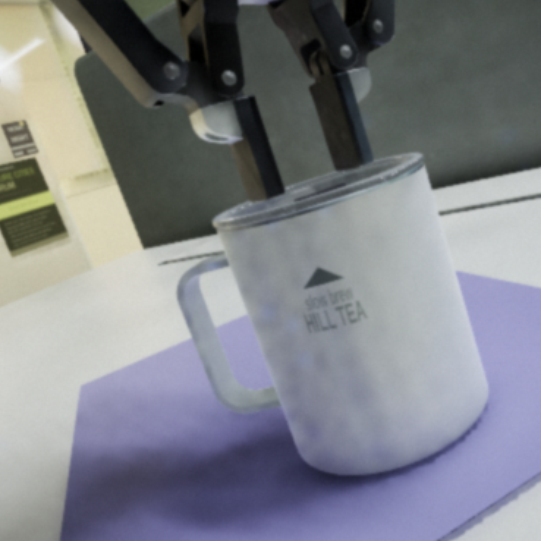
Operator: Which is nearer in depth, the white mug @ (408, 367) or the spot at (181, 110)?
Robot: The white mug @ (408, 367).
Operator: What's the camera's distance to the spot at (415, 402)? Measure in m. No need to be exact.
Robot: 0.20 meters.
Operator: Camera-to-spot at (273, 395) range? Measure in m. No need to be exact.
Robot: 0.26 meters.
